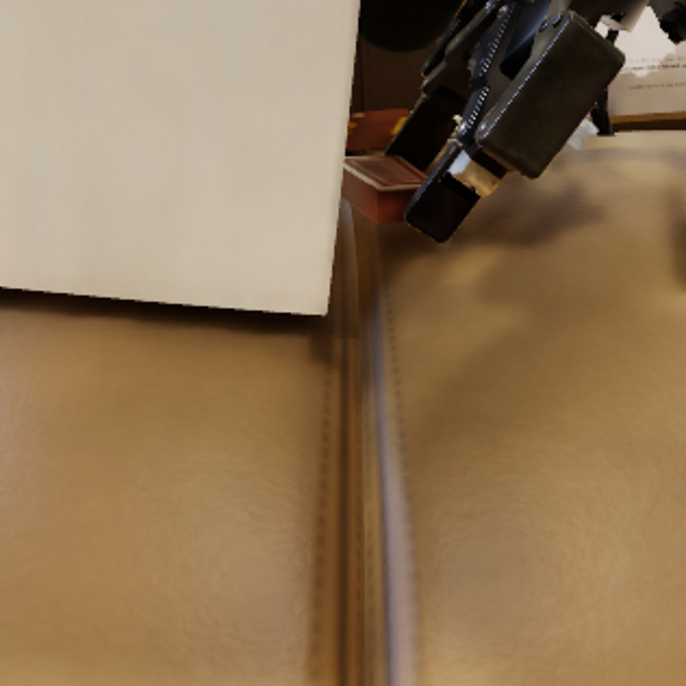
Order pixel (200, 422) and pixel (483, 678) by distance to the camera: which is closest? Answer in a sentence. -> Between pixel (200, 422) and pixel (483, 678), the one that comes first in depth is pixel (483, 678).
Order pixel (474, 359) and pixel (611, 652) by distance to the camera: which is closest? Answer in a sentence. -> Between pixel (474, 359) and pixel (611, 652), the one that comes first in depth is pixel (611, 652).
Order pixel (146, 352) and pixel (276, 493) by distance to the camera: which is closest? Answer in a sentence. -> Between pixel (146, 352) and pixel (276, 493), the one that comes first in depth is pixel (276, 493).
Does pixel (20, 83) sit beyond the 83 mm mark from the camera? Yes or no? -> yes
